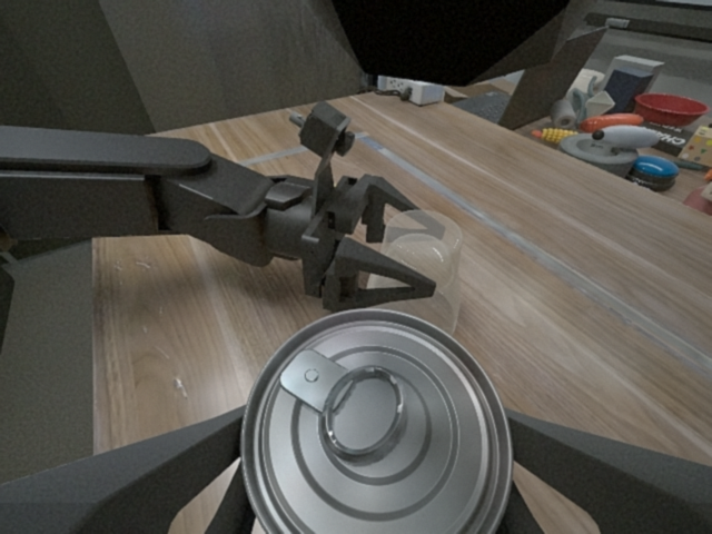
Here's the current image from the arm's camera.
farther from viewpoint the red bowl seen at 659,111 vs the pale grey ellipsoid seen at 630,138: the red bowl
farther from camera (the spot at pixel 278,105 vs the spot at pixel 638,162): the spot at pixel 278,105
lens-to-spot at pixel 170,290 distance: 350 mm
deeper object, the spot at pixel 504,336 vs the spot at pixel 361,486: the spot at pixel 504,336
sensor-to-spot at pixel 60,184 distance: 233 mm
